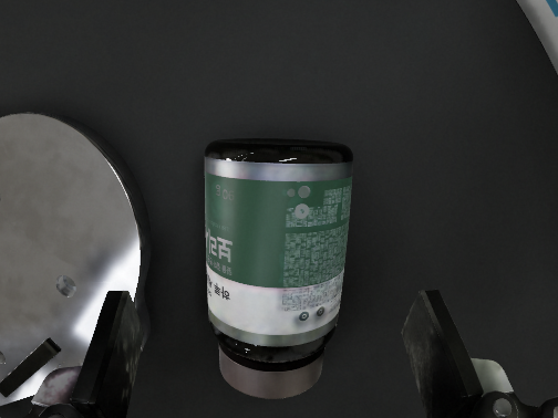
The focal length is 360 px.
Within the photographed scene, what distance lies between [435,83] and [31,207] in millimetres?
234

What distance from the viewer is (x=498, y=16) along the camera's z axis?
0.565ft

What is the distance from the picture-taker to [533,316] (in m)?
0.225

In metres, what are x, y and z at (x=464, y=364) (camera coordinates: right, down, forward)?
(0.048, 0.039, 0.078)

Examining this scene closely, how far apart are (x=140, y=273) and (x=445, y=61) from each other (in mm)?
205

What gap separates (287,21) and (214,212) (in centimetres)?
10.8

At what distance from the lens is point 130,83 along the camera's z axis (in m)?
0.171

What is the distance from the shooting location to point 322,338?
0.490 feet

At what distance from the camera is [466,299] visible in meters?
0.215

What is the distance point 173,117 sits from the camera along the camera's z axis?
0.177 m

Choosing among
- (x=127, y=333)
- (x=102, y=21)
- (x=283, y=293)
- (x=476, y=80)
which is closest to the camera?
(x=127, y=333)

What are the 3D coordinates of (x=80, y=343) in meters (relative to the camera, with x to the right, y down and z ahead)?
(-0.120, 0.082, 0.184)

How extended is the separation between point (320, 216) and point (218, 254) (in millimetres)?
43

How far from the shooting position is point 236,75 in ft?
0.573

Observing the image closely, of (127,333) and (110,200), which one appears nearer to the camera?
(127,333)

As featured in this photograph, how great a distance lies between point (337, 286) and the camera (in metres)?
0.149

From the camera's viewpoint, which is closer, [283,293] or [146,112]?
[283,293]
